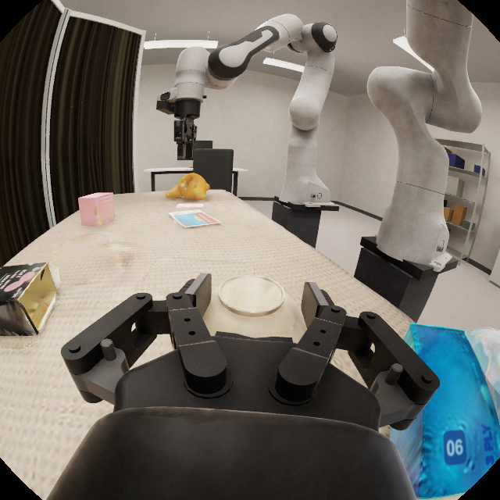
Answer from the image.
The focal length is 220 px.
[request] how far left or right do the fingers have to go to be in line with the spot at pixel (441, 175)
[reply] right by 32.9 cm
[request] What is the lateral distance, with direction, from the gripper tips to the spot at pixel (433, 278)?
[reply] right by 37.9 cm
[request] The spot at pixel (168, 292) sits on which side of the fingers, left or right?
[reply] left
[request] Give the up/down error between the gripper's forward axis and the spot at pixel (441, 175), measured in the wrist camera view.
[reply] up by 12.6 cm
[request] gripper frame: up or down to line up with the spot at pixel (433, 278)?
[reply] down
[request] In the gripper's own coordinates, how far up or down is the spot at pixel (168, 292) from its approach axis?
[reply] down by 4.4 cm
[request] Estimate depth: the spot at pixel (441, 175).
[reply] 28.2 cm
